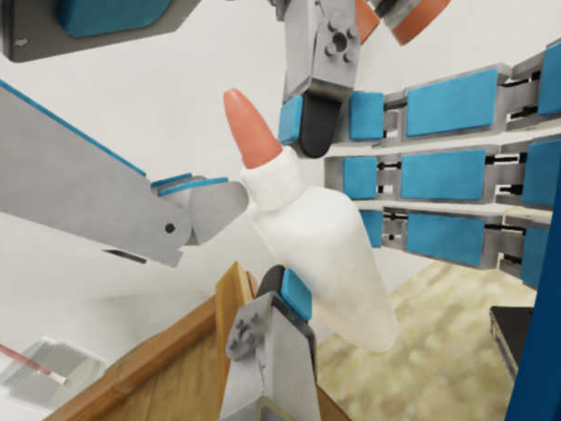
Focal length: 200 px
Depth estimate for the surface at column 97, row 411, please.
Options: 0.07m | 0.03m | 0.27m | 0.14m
0.27m

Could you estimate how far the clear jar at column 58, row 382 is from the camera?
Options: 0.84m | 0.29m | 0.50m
0.29m

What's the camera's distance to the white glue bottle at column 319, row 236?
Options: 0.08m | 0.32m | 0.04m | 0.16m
0.08m

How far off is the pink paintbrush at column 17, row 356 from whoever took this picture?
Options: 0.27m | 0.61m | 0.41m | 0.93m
0.27m

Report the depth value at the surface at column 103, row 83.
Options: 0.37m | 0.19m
0.37m

